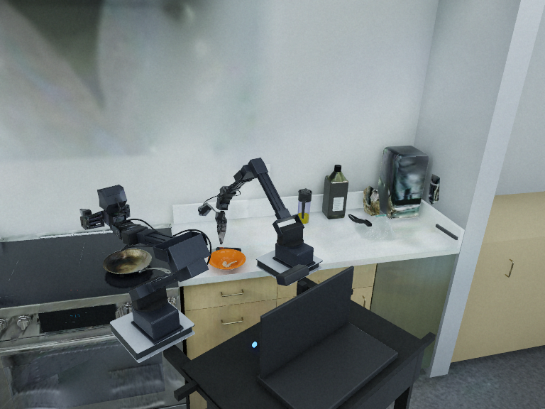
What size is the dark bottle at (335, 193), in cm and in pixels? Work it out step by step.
Actual size ≈ 26.9 cm
Edge pixels: (333, 219), (337, 171)
Size in the image = √((337 - 333)² + (219 - 171)²) = 48 px
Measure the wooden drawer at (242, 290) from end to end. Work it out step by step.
Actual size ≈ 42.4 cm
Edge pixels: (183, 298), (276, 287)
Size in the image = √((276 - 183)² + (298 - 287)²) = 94 px
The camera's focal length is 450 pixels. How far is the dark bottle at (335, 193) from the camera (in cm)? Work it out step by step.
Depth = focal length × actual size / size in the image = 450 × 26.9 / 48 = 252.2 cm
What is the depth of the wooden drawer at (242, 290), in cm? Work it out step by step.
Depth = focal length × actual size / size in the image = 450 × 42.4 / 94 = 203.0 cm
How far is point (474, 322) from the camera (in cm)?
254.5
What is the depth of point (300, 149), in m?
2.42
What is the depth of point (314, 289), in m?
1.20
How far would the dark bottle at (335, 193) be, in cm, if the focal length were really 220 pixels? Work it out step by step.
Depth = focal length × actual size / size in the image = 220 × 26.9 / 48 = 123.3 cm
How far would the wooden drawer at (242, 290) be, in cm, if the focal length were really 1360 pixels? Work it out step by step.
Depth = focal length × actual size / size in the image = 1360 × 42.4 / 94 = 613.4 cm
